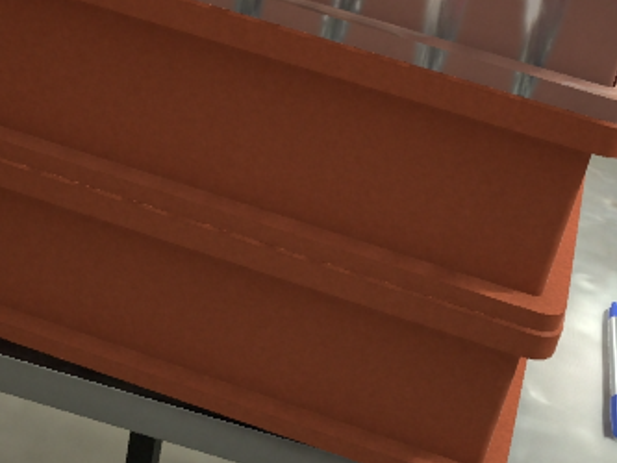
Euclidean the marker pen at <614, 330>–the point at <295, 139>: 37 cm.
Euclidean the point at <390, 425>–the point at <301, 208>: 14 cm.
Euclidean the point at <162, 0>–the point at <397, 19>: 12 cm.
